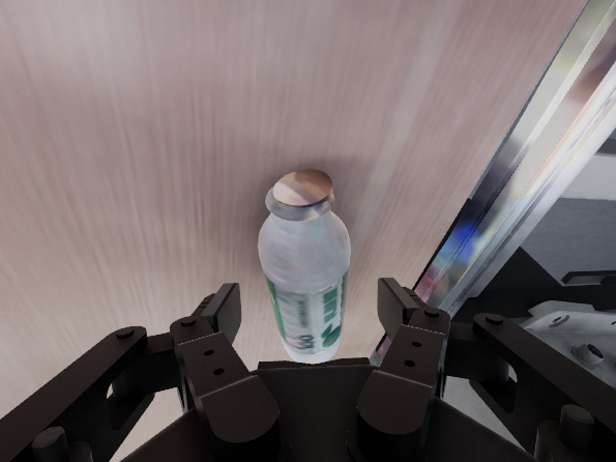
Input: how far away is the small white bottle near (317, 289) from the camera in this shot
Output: The camera sees the small white bottle near (317, 289) at a depth of 12.6 centimetres.
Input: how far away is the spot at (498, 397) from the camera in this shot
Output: The camera sees the spot at (498, 397) at a depth of 9.2 centimetres.
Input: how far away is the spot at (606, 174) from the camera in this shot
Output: The camera sees the spot at (606, 174) at a depth of 17.1 centimetres.
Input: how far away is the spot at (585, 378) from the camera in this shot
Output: The camera sees the spot at (585, 378) at a depth of 7.1 centimetres.
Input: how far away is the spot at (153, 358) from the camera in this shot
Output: The camera sees the spot at (153, 358) at a depth of 9.6 centimetres.
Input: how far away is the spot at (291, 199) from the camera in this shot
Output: The camera sees the spot at (291, 199) at a depth of 11.1 centimetres.
